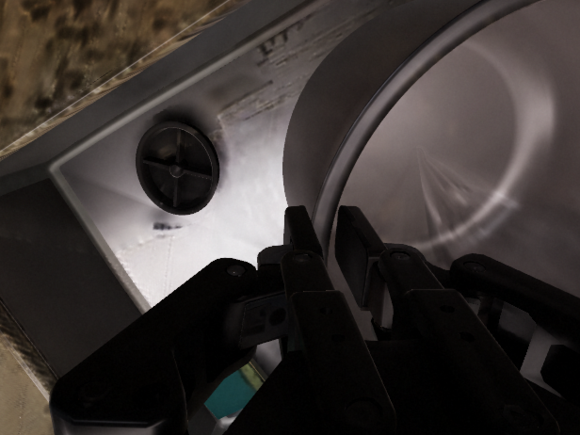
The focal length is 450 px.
Has the spot at column 337, row 72 got more than 0.39 m of space between it and the camera? (yes/no) No
How far away from the viewer does the sink stopper seen at column 173, row 153 sit? ~0.429 m
Distance, the sink stopper seen at column 173, row 153 to the spot at column 337, row 72? ~0.256 m
Find the depth of the spot at column 378, row 201. ~0.308 m
Tell me the distance between the camera and the spot at column 481, row 315. ~0.126 m
What is the distance between the camera and the spot at column 90, row 421? ~0.074 m
I'm trying to tell which is farther from the camera, the spot at column 176, row 75 or the spot at column 534, row 90. The spot at column 176, row 75
